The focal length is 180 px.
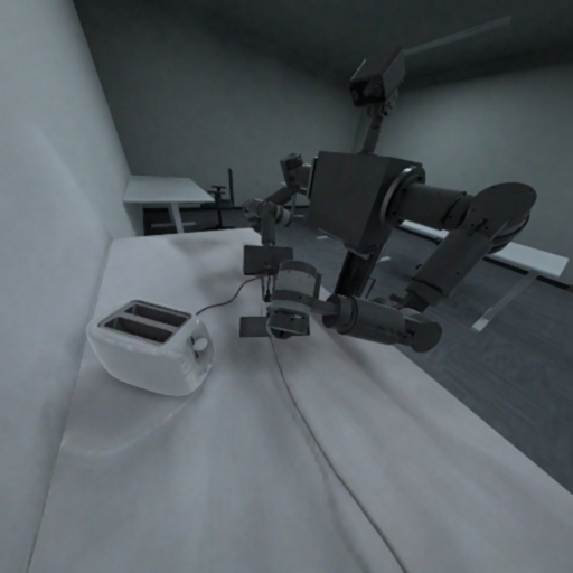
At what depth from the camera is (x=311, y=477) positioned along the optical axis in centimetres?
33.4

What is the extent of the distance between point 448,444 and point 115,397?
2.444 ft

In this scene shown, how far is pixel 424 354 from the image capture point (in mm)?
1520

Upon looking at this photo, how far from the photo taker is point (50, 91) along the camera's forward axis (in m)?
0.764

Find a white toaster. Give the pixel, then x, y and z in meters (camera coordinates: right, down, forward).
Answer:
(155, 335), at (-0.285, 0.105, 0.389)

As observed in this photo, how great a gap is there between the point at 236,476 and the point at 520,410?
197.8 centimetres

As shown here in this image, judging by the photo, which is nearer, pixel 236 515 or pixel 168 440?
pixel 236 515

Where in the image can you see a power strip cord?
(358, 503)

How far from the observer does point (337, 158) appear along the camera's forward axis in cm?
58.6

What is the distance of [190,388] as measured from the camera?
1.298 ft

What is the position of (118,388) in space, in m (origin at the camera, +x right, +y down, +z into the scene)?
(-0.388, 0.236, 0.415)

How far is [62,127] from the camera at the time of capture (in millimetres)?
774

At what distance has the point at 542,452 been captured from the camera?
1.040 m

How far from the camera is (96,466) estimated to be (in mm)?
316

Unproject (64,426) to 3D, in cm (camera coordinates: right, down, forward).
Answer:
(-44.5, 28.1, 36.1)

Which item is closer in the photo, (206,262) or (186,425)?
(186,425)

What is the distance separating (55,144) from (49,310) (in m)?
0.707

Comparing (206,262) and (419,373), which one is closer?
(419,373)

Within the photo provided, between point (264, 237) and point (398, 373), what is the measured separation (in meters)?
0.576
